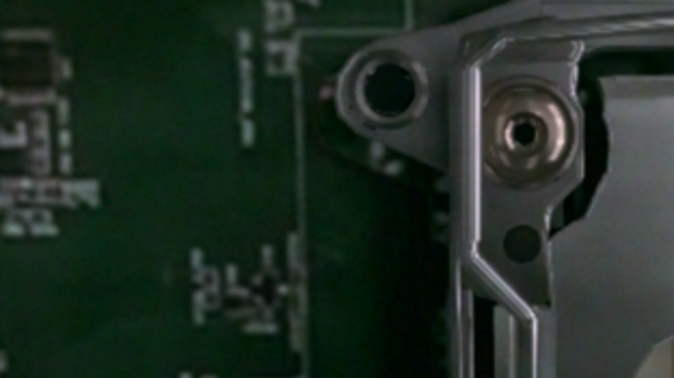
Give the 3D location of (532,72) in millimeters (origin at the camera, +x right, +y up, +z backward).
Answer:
(18, 11, -85)

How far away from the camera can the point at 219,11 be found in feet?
0.296

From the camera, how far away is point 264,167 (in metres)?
0.092

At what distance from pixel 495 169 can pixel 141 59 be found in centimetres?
3.5

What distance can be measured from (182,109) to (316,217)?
0.017 metres

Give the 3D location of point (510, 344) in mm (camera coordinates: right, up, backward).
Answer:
(16, -15, -88)

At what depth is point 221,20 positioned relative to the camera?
0.296ft

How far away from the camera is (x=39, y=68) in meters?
0.091

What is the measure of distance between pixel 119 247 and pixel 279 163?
18 mm

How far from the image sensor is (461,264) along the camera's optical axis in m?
0.087

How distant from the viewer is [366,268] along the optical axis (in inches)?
3.64

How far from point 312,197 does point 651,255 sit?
0.032 metres

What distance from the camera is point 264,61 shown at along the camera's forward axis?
0.297ft

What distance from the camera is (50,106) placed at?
0.091 m

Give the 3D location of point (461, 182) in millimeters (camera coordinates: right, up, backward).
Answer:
(11, 1, -84)

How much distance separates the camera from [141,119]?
0.300ft
